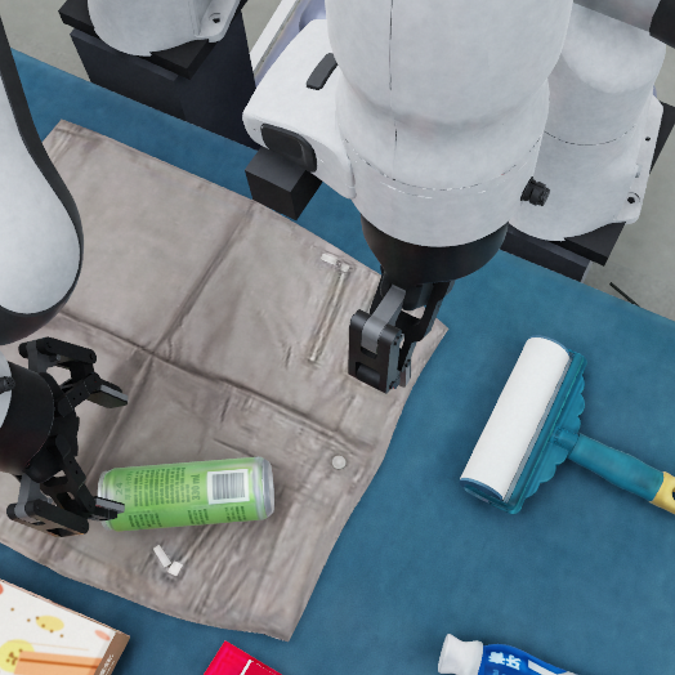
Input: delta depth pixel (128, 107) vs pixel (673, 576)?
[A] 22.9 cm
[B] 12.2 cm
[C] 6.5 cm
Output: A
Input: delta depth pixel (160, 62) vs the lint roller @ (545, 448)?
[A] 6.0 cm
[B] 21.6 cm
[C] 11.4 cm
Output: B
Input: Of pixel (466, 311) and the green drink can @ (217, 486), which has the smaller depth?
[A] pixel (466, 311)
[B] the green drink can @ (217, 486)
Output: B
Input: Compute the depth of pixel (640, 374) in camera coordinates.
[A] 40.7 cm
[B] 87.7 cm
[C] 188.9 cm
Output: B
